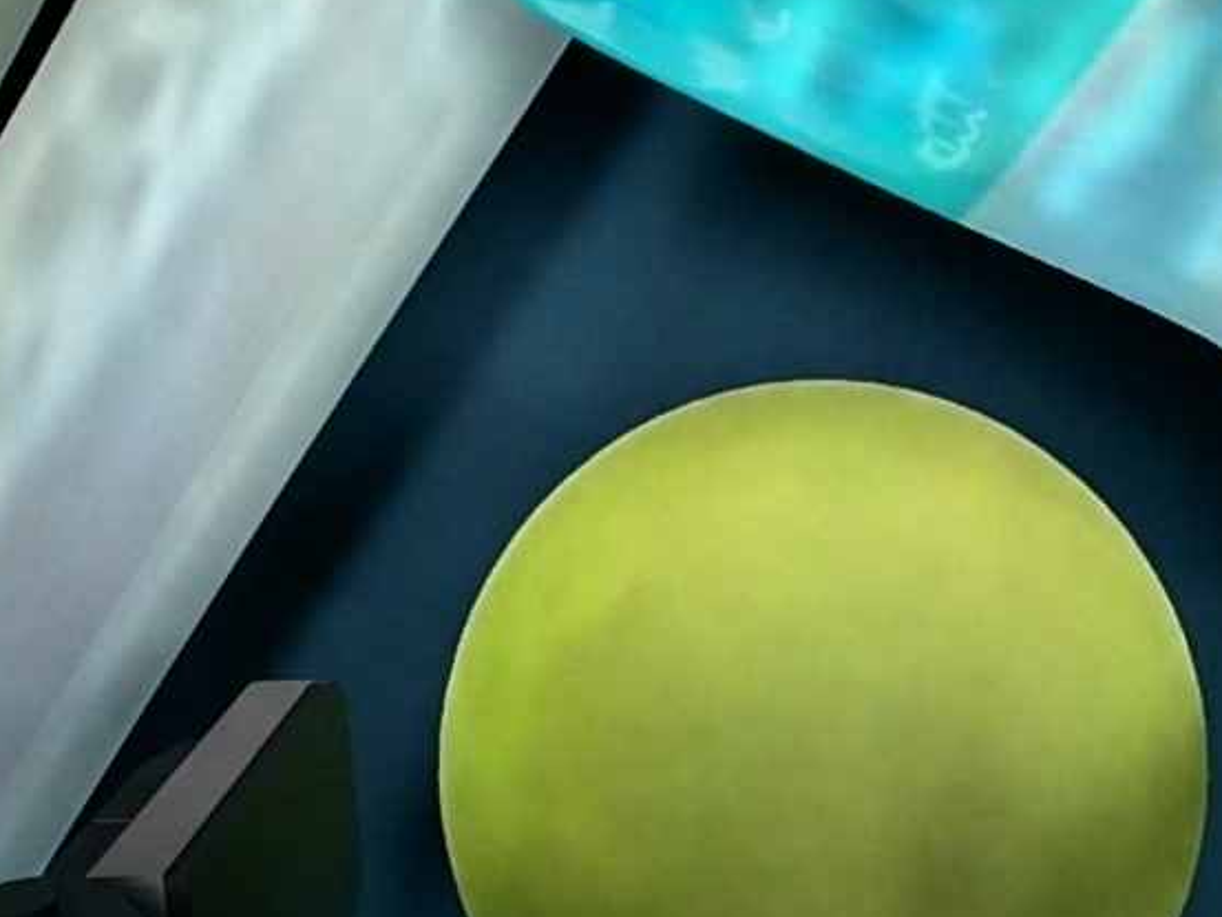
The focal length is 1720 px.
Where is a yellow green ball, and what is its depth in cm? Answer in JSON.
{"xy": [743, 869], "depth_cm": 12.2}
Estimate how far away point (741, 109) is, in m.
0.130
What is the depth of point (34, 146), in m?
0.144
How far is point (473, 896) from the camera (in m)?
0.139
